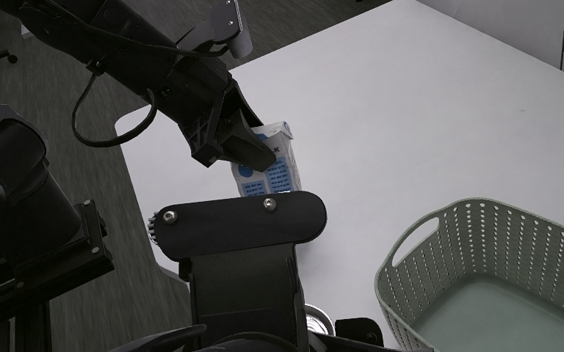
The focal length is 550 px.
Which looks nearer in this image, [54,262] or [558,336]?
[558,336]

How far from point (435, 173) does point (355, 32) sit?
41.8 centimetres

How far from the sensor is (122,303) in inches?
65.11

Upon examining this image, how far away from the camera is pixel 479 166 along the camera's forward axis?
645 mm

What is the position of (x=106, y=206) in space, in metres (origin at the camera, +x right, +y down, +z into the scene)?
(-0.658, 0.114, 2.049)

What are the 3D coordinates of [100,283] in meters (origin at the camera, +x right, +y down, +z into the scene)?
(-0.578, 0.342, 1.743)

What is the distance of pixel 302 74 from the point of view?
91.5 cm

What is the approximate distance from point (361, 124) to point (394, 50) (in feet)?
0.657

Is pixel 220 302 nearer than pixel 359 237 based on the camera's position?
Yes

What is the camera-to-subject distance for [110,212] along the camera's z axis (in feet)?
6.610

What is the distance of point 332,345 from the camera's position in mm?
262

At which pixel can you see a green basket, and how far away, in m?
(457, 307), 0.508 m

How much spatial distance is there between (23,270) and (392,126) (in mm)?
502

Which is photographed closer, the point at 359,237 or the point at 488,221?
the point at 488,221

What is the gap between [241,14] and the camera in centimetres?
48.8

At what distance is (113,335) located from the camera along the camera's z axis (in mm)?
1567

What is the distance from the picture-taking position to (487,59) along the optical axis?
0.812m

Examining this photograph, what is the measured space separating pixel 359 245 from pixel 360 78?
0.350 m
